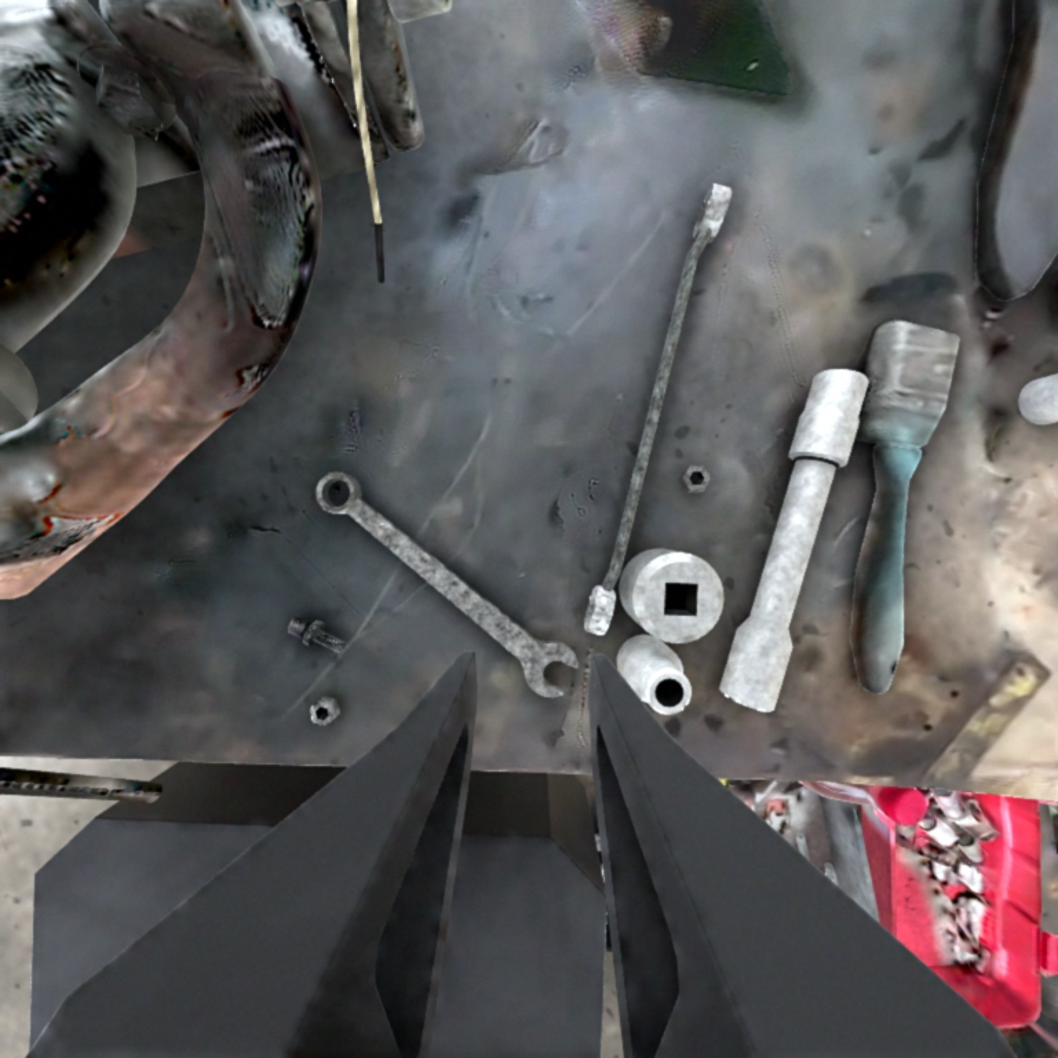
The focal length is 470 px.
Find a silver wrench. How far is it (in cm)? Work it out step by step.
Location: (484, 616)
Edge pixels: (317, 484), (546, 665)
Size in the image = √((546 - 317)² + (665 - 484)²) = 292 px
True size ≈ 13.3 cm
Depth = focal length · true size / size in the image = 470 · 13.3 / 292 = 21.4 cm
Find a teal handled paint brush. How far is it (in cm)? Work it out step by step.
Location: (908, 378)
Edge pixels: (852, 648), (912, 323)
Size in the image = √((912 - 852)² + (648 - 323)²) = 330 px
True size ≈ 14.5 cm
Depth = focal length · true size / size in the image = 470 · 14.5 / 330 = 20.7 cm
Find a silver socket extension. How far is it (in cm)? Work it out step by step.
Location: (741, 675)
Edge pixels: (745, 705), (844, 369)
Size in the image = √((844 - 745)² + (705 - 369)²) = 350 px
True size ≈ 14.7 cm
Depth = focal length · true size / size in the image = 470 · 14.7 / 350 = 19.7 cm
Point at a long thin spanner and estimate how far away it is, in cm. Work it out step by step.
Location: (704, 225)
Edge pixels: (593, 633), (720, 184)
Size in the image = √((720 - 593)² + (633 - 184)²) = 467 px
True size ≈ 19.5 cm
Depth = focal length · true size / size in the image = 470 · 19.5 / 467 = 19.6 cm
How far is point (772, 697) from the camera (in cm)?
19.6
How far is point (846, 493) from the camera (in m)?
0.217
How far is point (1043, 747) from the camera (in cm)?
21.7
